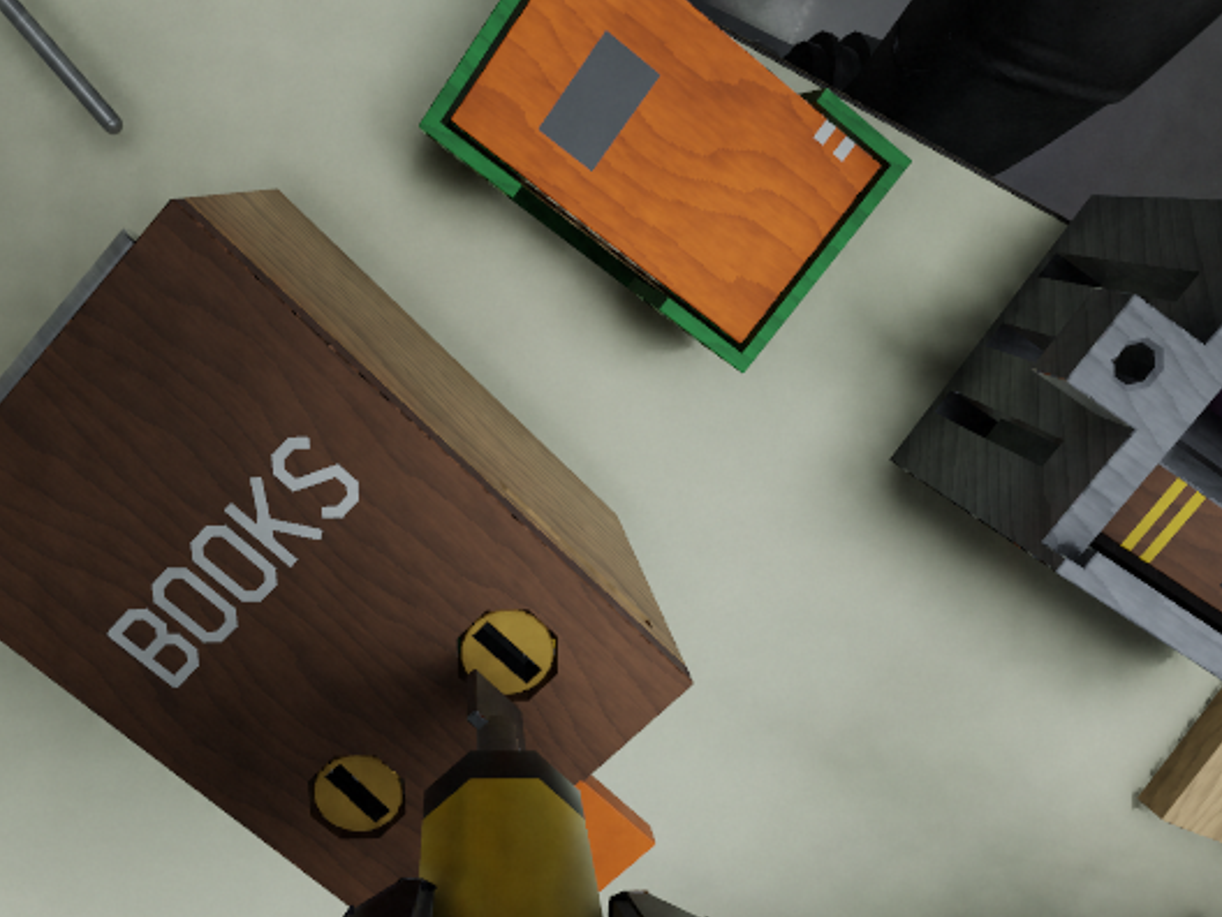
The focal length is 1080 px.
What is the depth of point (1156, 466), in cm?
20.3
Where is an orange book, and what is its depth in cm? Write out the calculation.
Pixel: (649, 149)
Edge pixels: (515, 21), (814, 251)
Apparent size = √((814 − 515)² + (251 − 21)²) = 377 px
Physical size ≈ 7.2 cm
Distance from the camera = focal length × physical size / apparent size = 1080 × 7.2 / 377 = 20.6 cm
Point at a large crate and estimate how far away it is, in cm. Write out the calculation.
Pixel: (193, 554)
Edge pixels: (36, 333), (654, 845)
Apparent size = √((654 − 36)² + (845 − 333)²) = 803 px
Physical size ≈ 13.5 cm
Distance from the camera = focal length × physical size / apparent size = 1080 × 13.5 / 803 = 18.2 cm
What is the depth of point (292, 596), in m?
0.18
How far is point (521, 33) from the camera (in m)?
0.20
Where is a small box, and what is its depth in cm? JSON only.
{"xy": [871, 137], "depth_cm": 20.4}
